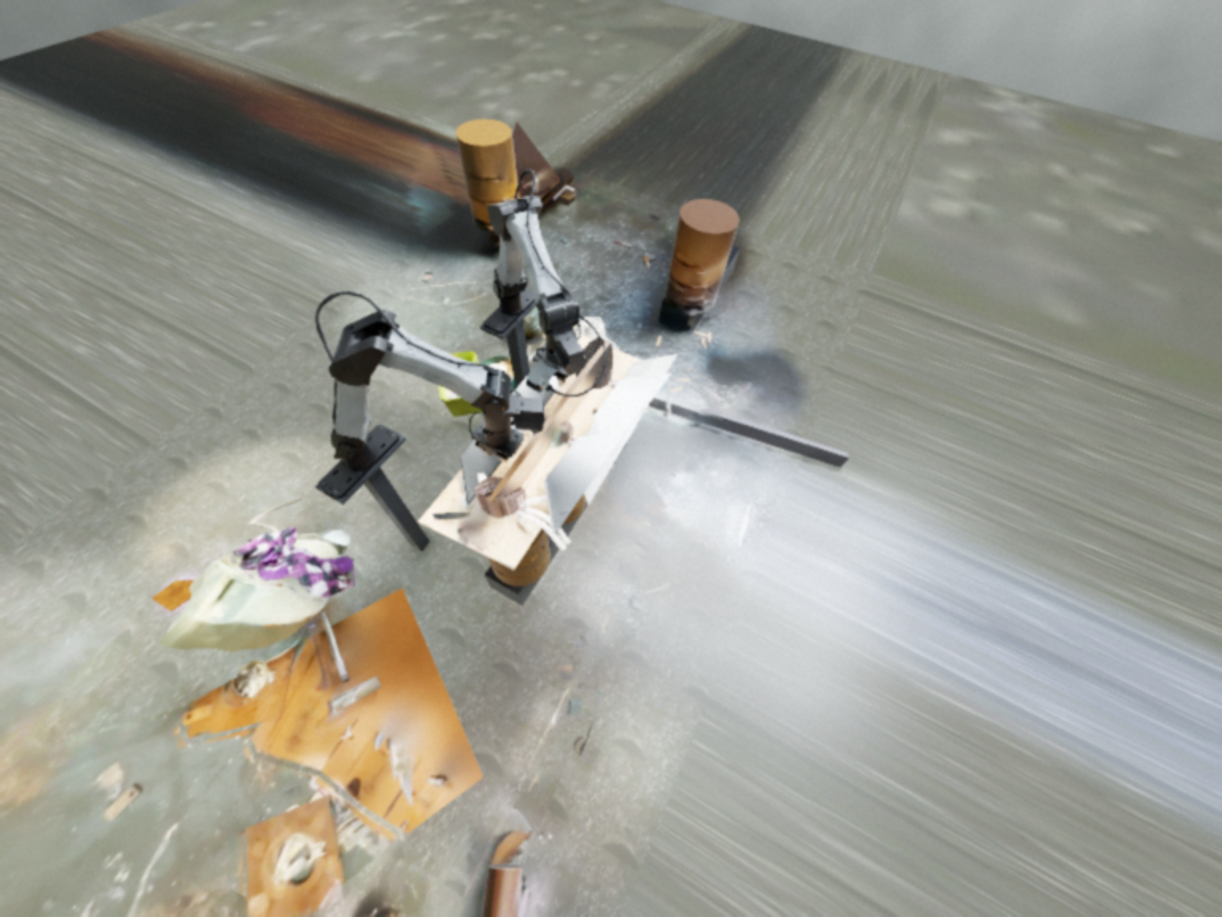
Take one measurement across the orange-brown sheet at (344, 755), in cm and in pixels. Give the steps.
Real size ~ 51.0 cm
Endpoints: (288, 649), (377, 815)
Apparent size = sqrt((377 - 288)**2 + (815 - 649)**2) = 188 px
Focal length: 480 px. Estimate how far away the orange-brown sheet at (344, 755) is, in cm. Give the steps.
Depth = focal length * real size / apparent size = 480 * 51.0 / 188 = 130.2 cm
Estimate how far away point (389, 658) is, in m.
1.384
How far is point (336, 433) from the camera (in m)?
1.008
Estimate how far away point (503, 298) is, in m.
1.385
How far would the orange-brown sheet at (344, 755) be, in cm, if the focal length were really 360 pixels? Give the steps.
Depth = focal length * real size / apparent size = 360 * 51.0 / 188 = 97.7 cm
